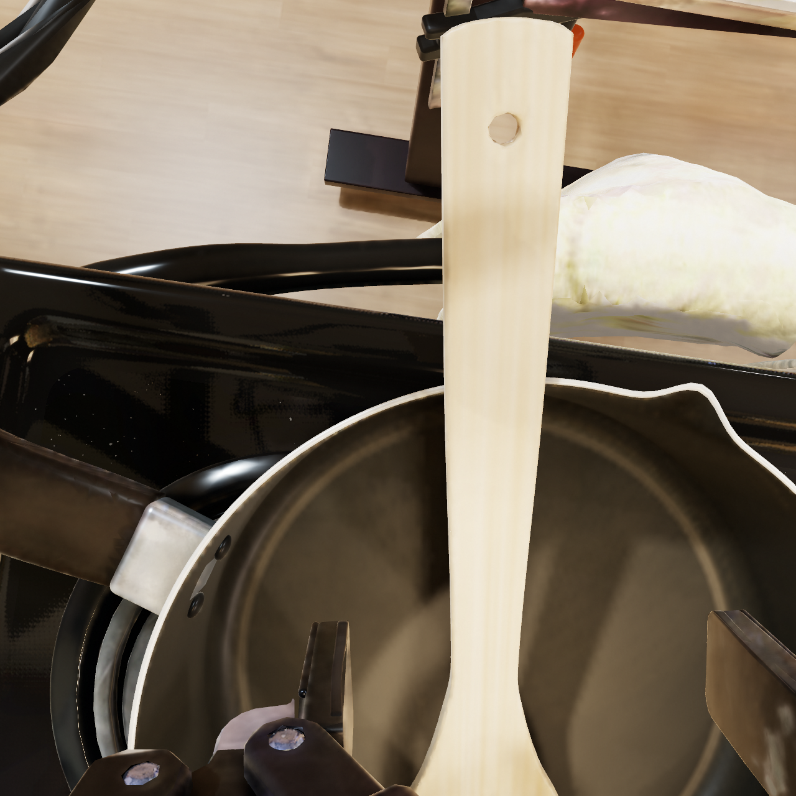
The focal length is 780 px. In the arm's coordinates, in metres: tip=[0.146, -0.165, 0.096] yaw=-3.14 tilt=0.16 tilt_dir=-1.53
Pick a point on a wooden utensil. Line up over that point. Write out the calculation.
Wooden utensil: at (505, 278)
Where the gripper would land: (485, 581)
Gap right in the picture ≈ 0.002 m
Gap up in the picture ≈ 0.079 m
Picture right, in the arm's axes = (cos(yaw), sin(yaw)) = (cos(-3.14), sin(-3.14)) = (-1.000, -0.002)
Picture up, in the arm's axes = (-sin(yaw), cos(yaw)) = (0.002, -1.000)
Move = gap right · picture right + gap up · picture up = 0.002 · (-1.000, -0.002) + 0.079 · (0.002, -1.000) = (-0.002, -0.079) m
New position = tip + move = (0.146, -0.165) + (-0.002, -0.079) = (0.144, -0.244) m
Length of the move = √((-0.002)² + (-0.079)²) = 0.079 m
Already lined up (within 0.02 m)? 0.079 ≥ 0.02, so no
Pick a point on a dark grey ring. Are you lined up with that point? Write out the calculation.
Dark grey ring: at (106, 693)
Where the gripper would land: (485, 581)
Gap right in the picture ≈ -0.134 m
Gap up in the picture ≈ -0.055 m
Picture right, in the arm's axes = (cos(yaw), sin(yaw)) = (cos(-3.14), sin(-3.14)) = (-1.000, -0.002)
Picture up, in the arm's axes = (-sin(yaw), cos(yaw)) = (0.002, -1.000)
Move = gap right · picture right + gap up · picture up = -0.134 · (-1.000, -0.002) + (-0.055) · (0.002, -1.000) = (0.134, 0.055) m
New position = tip + move = (0.146, -0.165) + (0.134, 0.055) = (0.280, -0.110) m
Length of the move = √(0.134² + 0.055²) = 0.145 m
Lined up (within 0.02 m)? 0.145 ≥ 0.02, so no
